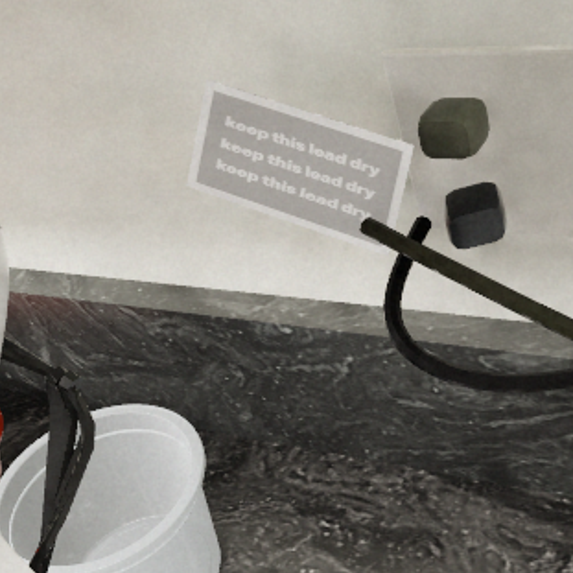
measured depth of point 253,426 ... 688 mm
viewer distance to point 317,48 ... 519 mm
camera depth of point 179,268 ... 661 mm
sensor-to-point 422,502 distance ... 618 mm
sensor-to-point 336,264 distance ... 599 mm
sensor-to-point 456,144 distance ... 477 mm
